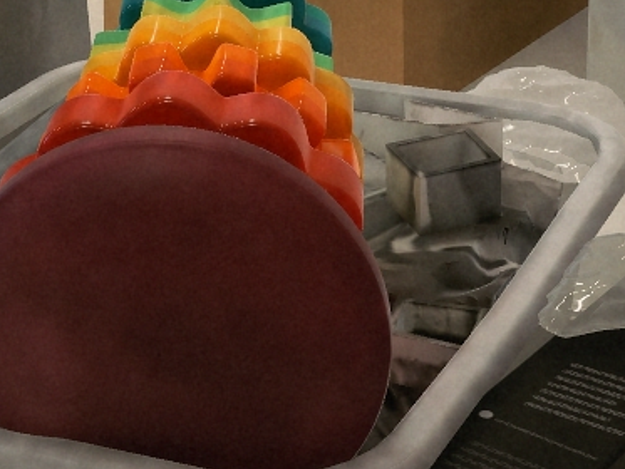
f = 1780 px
### What depth would a depth sensor at the camera report for point (165, 10)? Measure in cm.
73.0 centimetres

### Where along the depth axis is the stacking toy seen at (210, 250), counting from the camera? Measure in cm.
57.6 centimetres

### I want to know how far the crumpled plastic bag seen at (582, 304) is from the camera. Measure in cm.
66.7 centimetres

### Of point (186, 104) and the grey hollow bracket seen at (438, 180), which sits deeper in the scene?
the grey hollow bracket seen at (438, 180)

### Between point (366, 355) and point (483, 121), what's closest to the camera?
point (366, 355)

### what is distance of point (297, 350) to the camera
Measure in cm.
58.9 centimetres

